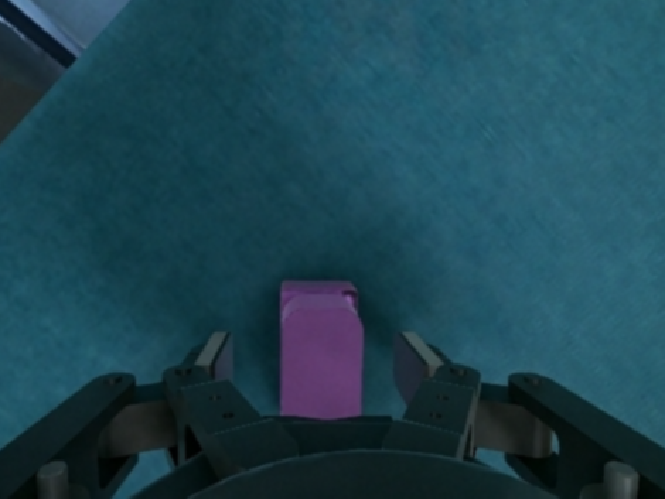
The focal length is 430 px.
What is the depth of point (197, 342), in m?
0.19
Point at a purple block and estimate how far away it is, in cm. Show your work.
Pixel: (328, 328)
Edge pixels: (280, 350), (363, 350)
Span in the image = 363 - 280 = 83 px
Actual span ~ 2.8 cm
Depth = focal length * actual span / span in the image = 430 * 2.8 / 83 = 14.5 cm
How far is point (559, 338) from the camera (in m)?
0.19
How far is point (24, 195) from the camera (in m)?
0.18
